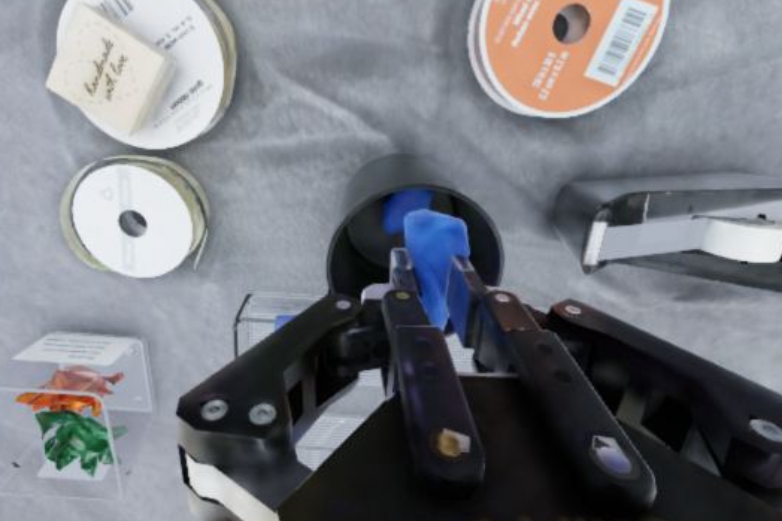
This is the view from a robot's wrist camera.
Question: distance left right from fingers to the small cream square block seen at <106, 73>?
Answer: Left 165 mm.

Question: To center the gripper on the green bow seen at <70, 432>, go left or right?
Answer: Left.

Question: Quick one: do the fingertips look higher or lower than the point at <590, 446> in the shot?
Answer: Higher.

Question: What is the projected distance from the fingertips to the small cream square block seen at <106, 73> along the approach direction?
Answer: About 77 mm.

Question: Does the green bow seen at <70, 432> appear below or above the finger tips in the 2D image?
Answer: Below.

